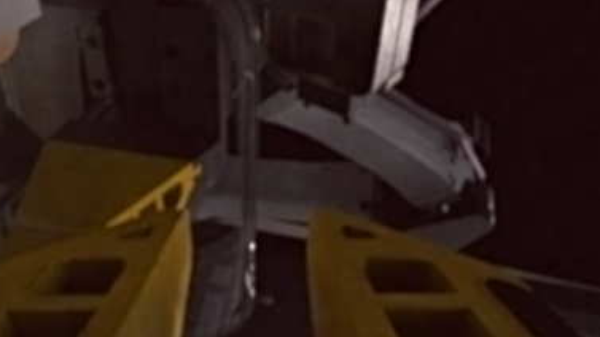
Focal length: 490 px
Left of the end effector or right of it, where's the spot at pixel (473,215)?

right

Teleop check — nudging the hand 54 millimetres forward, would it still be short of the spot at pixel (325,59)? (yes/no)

yes

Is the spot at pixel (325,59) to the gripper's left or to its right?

right

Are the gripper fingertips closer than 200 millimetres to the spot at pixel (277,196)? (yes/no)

no

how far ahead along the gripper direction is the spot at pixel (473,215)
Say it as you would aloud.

one hundred ninety-three millimetres

